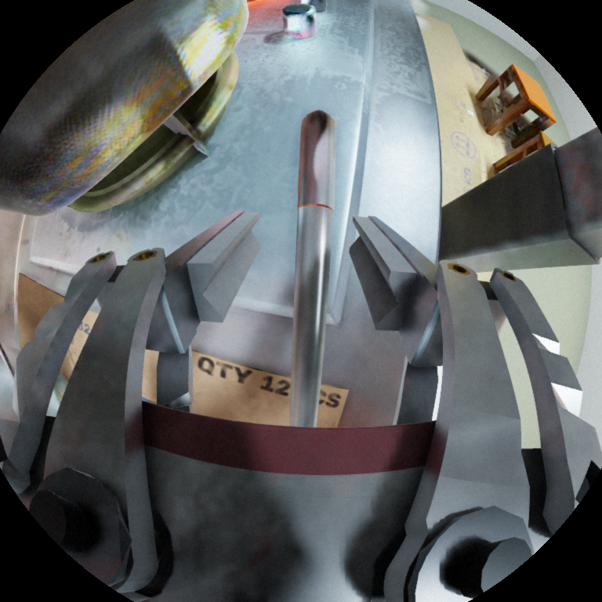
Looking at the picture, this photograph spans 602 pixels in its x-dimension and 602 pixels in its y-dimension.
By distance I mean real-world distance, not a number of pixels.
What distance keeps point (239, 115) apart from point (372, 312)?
207 mm

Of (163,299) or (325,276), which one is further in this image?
(325,276)

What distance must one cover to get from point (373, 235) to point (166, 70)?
13.0 centimetres

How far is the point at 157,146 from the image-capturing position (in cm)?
15.6

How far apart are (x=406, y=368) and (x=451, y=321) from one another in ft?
0.102

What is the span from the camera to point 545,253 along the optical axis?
0.234 metres

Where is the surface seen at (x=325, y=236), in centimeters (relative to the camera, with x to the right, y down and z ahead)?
(1.4, -3.7, 13.4)

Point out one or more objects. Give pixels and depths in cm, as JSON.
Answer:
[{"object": "wooden stool", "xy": [511, 145], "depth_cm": 83.6}]

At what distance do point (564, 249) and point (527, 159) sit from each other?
156 millimetres

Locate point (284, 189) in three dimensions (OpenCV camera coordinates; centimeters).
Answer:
(-1.2, -8.4, 16.5)

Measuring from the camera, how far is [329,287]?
0.169m

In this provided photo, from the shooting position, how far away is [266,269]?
6.65 inches

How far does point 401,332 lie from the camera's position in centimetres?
6.4

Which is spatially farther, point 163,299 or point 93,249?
point 93,249

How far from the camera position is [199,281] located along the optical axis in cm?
6.0

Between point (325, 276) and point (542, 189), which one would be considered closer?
point (325, 276)

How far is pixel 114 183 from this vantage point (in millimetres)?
143

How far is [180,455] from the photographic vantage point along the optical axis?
1.7cm
